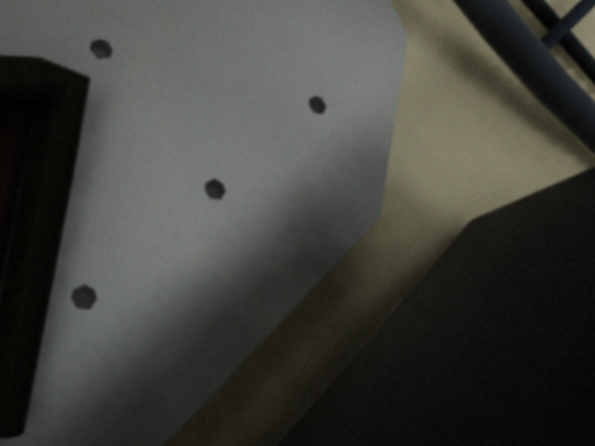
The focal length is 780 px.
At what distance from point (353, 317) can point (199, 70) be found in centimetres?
7.1

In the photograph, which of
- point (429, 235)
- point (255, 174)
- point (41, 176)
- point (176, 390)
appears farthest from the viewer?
point (429, 235)

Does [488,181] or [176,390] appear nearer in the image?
[176,390]

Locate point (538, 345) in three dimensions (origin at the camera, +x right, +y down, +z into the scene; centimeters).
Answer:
(3.8, 1.9, 12.6)

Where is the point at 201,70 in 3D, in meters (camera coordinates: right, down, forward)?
(-0.023, -0.036, 0.182)

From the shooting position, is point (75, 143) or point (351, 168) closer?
point (75, 143)

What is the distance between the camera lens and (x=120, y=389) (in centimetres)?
15.1

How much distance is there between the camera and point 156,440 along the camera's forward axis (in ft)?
0.497

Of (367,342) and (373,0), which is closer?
(367,342)

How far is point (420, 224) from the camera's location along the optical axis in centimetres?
21.4

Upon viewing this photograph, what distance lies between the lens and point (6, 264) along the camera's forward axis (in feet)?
0.415

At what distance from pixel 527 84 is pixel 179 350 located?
141 millimetres

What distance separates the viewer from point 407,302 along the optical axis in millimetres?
193

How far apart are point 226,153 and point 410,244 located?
6.0 centimetres

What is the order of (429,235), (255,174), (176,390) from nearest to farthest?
(176,390)
(255,174)
(429,235)

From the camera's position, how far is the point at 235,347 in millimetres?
166

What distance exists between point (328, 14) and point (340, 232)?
0.061 m

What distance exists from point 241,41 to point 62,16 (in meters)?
0.044

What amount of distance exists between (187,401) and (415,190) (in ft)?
0.305

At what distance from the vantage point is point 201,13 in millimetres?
187

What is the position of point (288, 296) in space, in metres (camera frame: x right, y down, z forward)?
(-0.002, 0.016, 0.176)

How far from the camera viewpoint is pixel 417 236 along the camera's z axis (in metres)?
0.212

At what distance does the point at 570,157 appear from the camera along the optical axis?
254 millimetres
